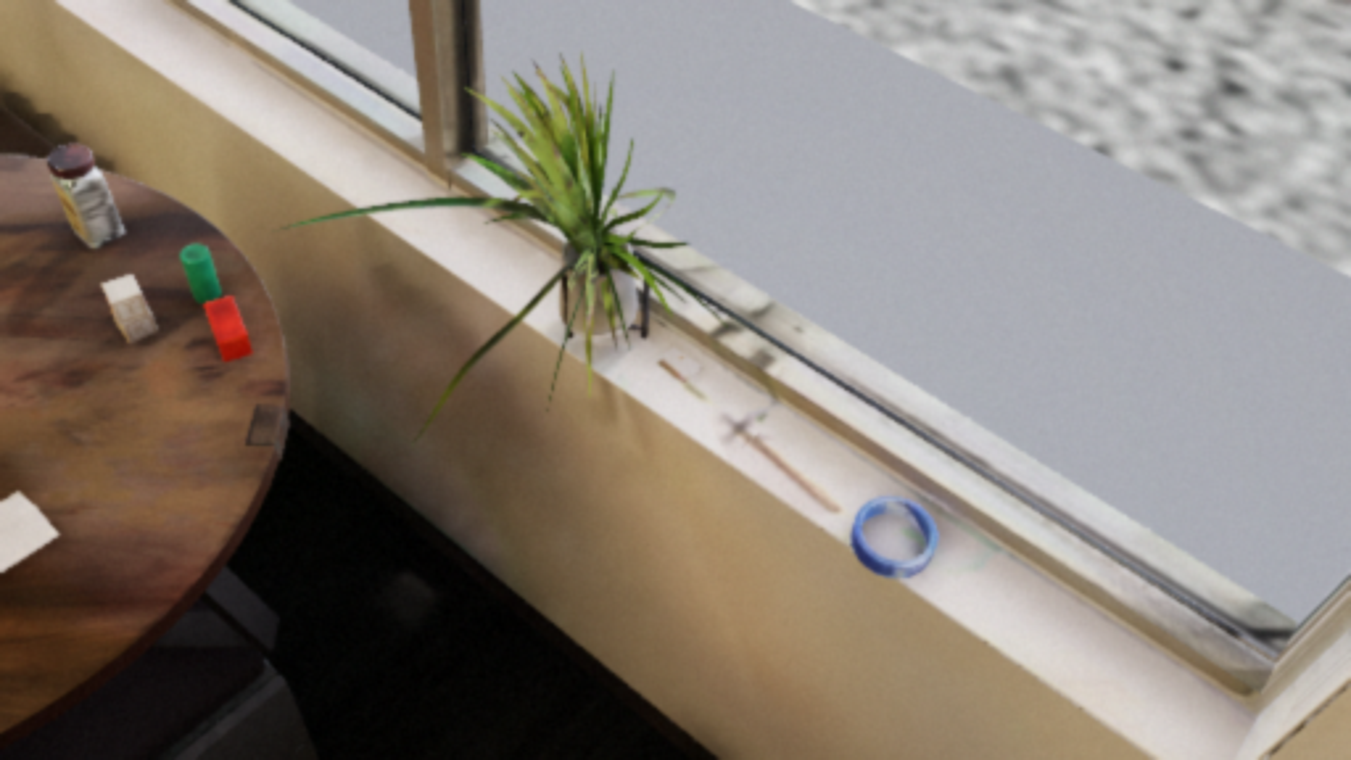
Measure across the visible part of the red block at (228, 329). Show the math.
Actual span ≈ 6.6 cm
Edge pixels: (219, 299), (238, 358)
Span in the image = √((238 − 219)² + (358 − 299)²) = 62 px
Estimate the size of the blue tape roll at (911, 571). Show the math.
Actual span ≈ 9.7 cm
Edge pixels: (852, 523), (933, 550)
Span in the image = √((933 − 852)² + (550 − 523)²) = 85 px
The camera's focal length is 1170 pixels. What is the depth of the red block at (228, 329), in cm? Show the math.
Distance from the camera = focal length × actual span / span in the image = 1170 × 6.6 / 62 = 124.5 cm
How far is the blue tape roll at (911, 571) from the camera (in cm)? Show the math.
Distance from the camera = focal length × actual span / span in the image = 1170 × 9.7 / 85 = 133.5 cm
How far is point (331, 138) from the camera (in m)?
1.728
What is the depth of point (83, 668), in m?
0.962
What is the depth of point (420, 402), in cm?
190.0
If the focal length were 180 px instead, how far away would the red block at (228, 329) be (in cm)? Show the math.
Distance from the camera = focal length × actual span / span in the image = 180 × 6.6 / 62 = 19.2 cm
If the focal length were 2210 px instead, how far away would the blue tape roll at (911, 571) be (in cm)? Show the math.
Distance from the camera = focal length × actual span / span in the image = 2210 × 9.7 / 85 = 252.2 cm
